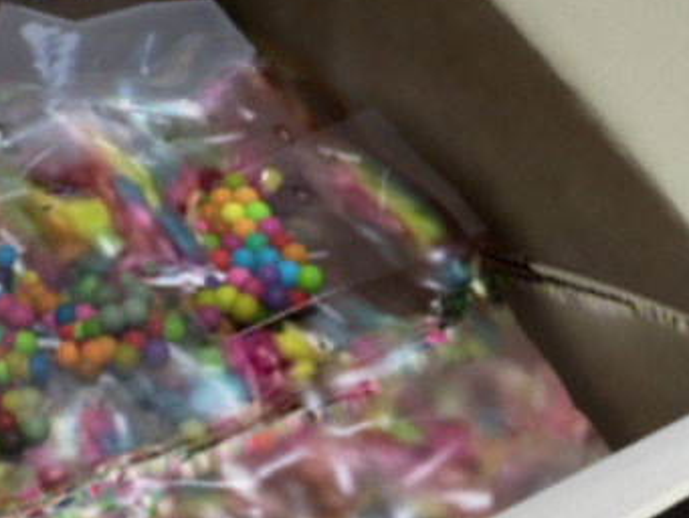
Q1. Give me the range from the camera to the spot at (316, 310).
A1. approx. 55.6 cm

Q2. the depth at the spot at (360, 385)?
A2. approx. 53.7 cm

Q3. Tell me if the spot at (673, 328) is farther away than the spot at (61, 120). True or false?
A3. false

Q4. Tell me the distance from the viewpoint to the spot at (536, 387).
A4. approx. 54.7 cm

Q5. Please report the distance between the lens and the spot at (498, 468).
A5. approx. 53.2 cm

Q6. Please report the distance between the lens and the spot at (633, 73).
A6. approx. 49.4 cm

